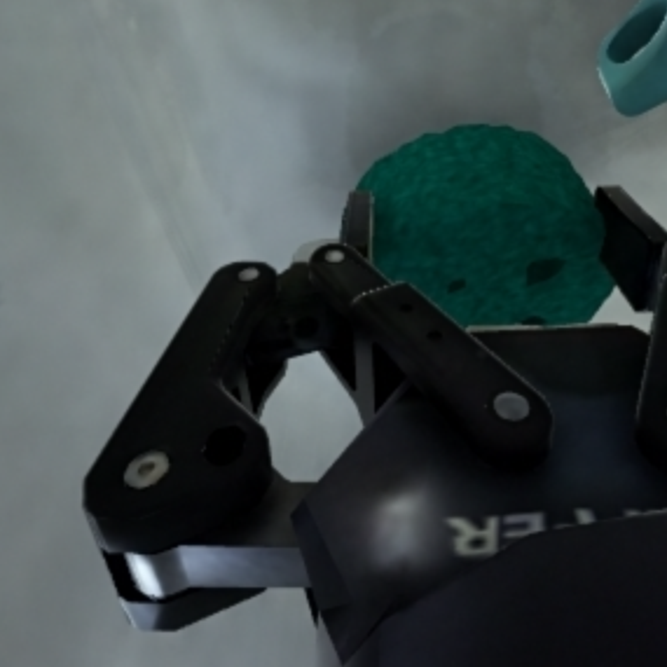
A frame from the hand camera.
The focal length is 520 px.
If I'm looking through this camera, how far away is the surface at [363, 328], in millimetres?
The camera is 101 mm from the surface at [363, 328].
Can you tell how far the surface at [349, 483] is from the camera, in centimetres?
Depth: 7.9 cm.
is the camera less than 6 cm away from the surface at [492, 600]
Yes
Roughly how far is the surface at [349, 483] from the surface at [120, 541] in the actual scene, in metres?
0.030 m or so.
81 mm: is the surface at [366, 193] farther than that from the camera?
Yes
